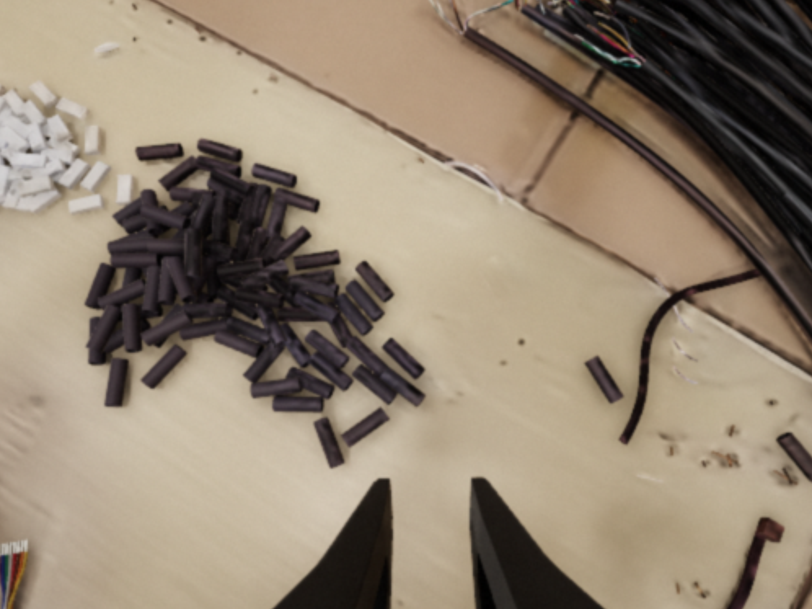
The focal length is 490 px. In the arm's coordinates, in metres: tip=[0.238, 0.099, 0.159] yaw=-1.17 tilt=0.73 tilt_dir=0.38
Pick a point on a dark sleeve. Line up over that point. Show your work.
Dark sleeve: pixel (794, 446)
Spot straight below the gripper: (423, 485)
Gap right in the image ≈ 0.152 m
Gap up in the image ≈ 0.015 m
Image right, in the arm's axes = (cos(yaw), sin(yaw)) = (cos(-1.17), sin(-1.17)) = (0.390, -0.921)
Image up, in the arm's axes = (-sin(yaw), cos(yaw)) = (0.921, 0.390)
Move = gap right * image right + gap up * image up = 0.152 * (0.390, -0.921) + 0.015 * (0.921, 0.390) = (0.073, -0.134) m
Target = tip + move = (0.238, 0.099) + (0.073, -0.134) = (0.311, -0.035) m
Distance to move = sqrt(0.073^2 + (-0.134)^2) = 0.153 m
Lined up to begin with (within 0.02 m)? 0.153 >= 0.02, so no
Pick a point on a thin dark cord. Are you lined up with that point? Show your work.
Thin dark cord: pixel (745, 585)
Spot straight below the gripper: (423, 485)
Gap right in the image ≈ 0.124 m
Gap up in the image ≈ -0.037 m
Image right, in the arm's axes = (cos(yaw), sin(yaw)) = (cos(-1.17), sin(-1.17)) = (0.390, -0.921)
Image up, in the arm's axes = (-sin(yaw), cos(yaw)) = (0.921, 0.390)
Move = gap right * image right + gap up * image up = 0.124 * (0.390, -0.921) + (-0.037) * (0.921, 0.390) = (0.014, -0.129) m
Target = tip + move = (0.238, 0.099) + (0.014, -0.129) = (0.252, -0.030) m
Distance to move = sqrt(0.014^2 + (-0.129)^2) = 0.130 m
Lined up (within 0.02 m)? 0.130 >= 0.02, so no
